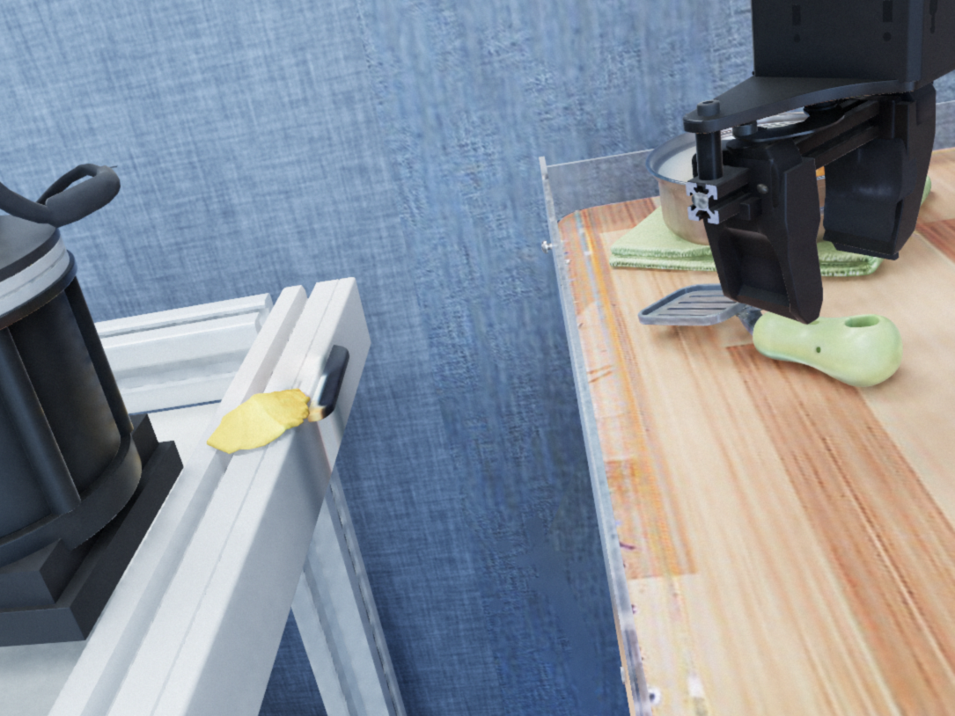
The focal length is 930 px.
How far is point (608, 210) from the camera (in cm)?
47.9
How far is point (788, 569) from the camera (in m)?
0.227
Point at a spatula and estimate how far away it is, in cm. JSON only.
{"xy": [877, 358], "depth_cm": 27.8}
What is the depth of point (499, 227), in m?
0.566
